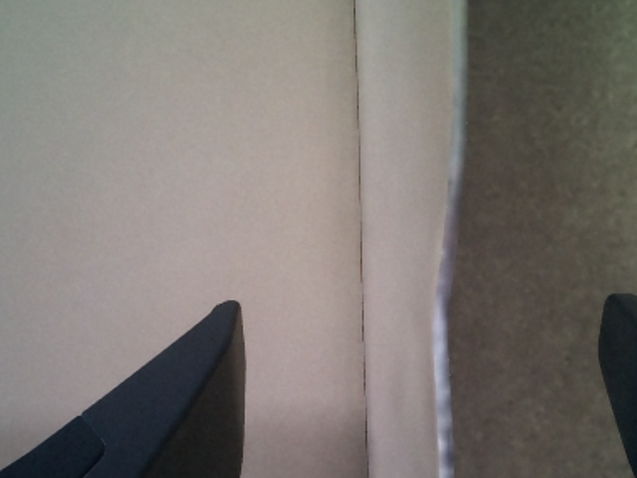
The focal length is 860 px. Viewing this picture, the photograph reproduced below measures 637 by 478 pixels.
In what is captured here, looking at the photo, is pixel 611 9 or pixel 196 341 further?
pixel 611 9

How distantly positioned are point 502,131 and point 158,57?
3.18 inches

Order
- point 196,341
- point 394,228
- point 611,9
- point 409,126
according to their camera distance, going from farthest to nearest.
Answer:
point 611,9 → point 394,228 → point 409,126 → point 196,341

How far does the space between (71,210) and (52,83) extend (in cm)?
3.0

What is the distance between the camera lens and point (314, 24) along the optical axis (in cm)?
19.6

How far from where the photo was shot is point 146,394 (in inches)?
3.08

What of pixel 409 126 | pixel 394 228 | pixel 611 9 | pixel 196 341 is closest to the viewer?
pixel 196 341

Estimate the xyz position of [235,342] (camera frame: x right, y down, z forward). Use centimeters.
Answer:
(-0.9, 1.2, 9.6)

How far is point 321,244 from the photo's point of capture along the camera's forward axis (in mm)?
201

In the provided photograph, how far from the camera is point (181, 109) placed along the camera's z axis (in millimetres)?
198

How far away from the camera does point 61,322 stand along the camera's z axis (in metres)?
0.20

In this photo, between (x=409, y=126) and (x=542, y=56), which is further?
(x=542, y=56)

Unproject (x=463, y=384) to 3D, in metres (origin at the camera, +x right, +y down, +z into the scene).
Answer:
(0.034, 0.035, 0.206)

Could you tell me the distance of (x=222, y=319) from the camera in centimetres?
9.8

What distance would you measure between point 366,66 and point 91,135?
2.71 inches

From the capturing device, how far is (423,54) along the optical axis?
0.10 meters

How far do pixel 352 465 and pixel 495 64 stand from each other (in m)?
0.10

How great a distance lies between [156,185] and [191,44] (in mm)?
33

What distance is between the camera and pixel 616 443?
0.21 meters

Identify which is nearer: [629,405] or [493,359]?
[629,405]

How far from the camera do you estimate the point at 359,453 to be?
20.5 centimetres

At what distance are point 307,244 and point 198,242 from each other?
0.03 m

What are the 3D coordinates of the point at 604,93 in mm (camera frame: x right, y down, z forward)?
(65, -33, 199)
